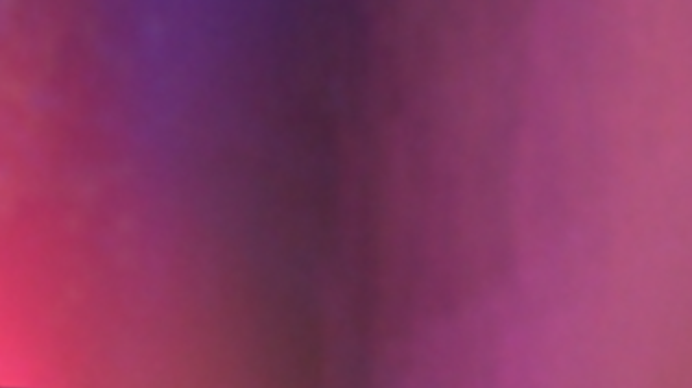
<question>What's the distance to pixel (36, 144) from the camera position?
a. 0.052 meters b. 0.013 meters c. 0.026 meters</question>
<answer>a.</answer>
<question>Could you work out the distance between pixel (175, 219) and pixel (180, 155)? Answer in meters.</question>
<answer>0.002 meters</answer>
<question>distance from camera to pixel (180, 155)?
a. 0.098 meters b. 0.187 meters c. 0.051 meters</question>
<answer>c.</answer>
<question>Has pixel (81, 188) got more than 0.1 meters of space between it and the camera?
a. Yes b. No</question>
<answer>b.</answer>
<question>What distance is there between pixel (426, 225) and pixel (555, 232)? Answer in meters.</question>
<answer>0.004 meters</answer>
